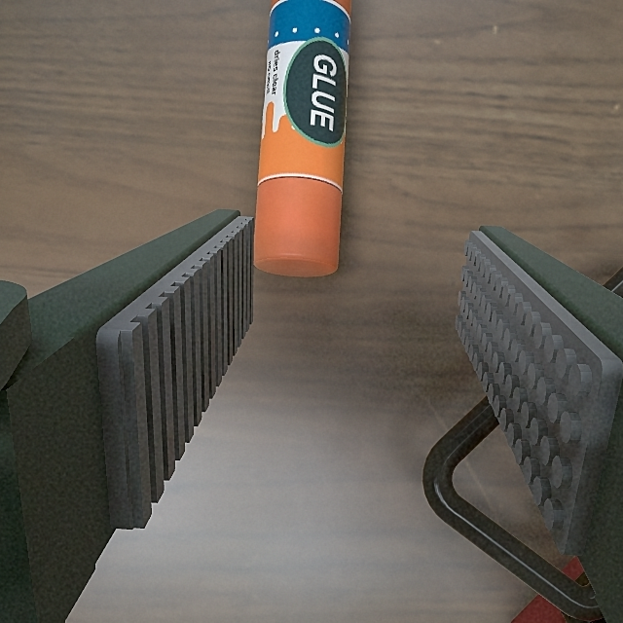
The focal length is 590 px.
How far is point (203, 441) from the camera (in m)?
0.193
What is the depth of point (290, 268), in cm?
18.7
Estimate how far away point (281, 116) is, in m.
0.183
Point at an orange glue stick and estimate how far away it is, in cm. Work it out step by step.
Position in the image: (295, 39)
Edges: (264, 92), (346, 96)
Size in pixels = √((346 - 264)² + (96 - 92)²) = 82 px
Physical size ≈ 2.6 cm
Distance from the camera = focal length × physical size / size in pixels = 590 × 2.6 / 82 = 18.7 cm
